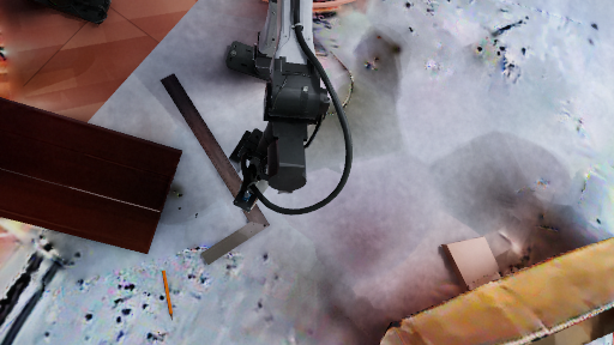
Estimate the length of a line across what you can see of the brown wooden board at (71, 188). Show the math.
True span ≈ 25.1 cm
Opposite edges: (59, 232), (91, 123)
Span in the image = √((91 − 59)² + (232 − 123)²) = 114 px
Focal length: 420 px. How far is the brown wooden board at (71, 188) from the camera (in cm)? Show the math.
Depth = focal length × true span / span in the image = 420 × 25.1 / 114 = 92.5 cm
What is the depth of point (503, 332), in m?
0.806
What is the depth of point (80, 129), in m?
0.958
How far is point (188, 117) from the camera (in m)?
1.015
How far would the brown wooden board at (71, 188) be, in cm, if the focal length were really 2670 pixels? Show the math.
Depth = focal length × true span / span in the image = 2670 × 25.1 / 114 = 587.9 cm
